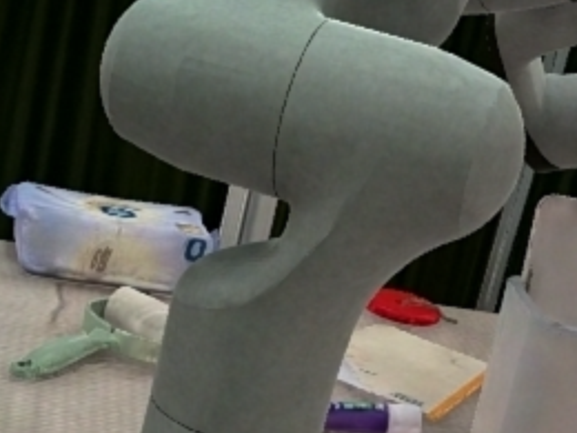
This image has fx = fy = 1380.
**From this vantage point, how far off is the surface at (347, 149) (cm)? Digits only.**
75.8

**The lilac tissue pack at (114, 240) is how far from the camera (cm)? Digits only.**
147.5

**How far is the lint roller at (132, 323) from me, looking through this camera (cm)? Digits only.**
133.6

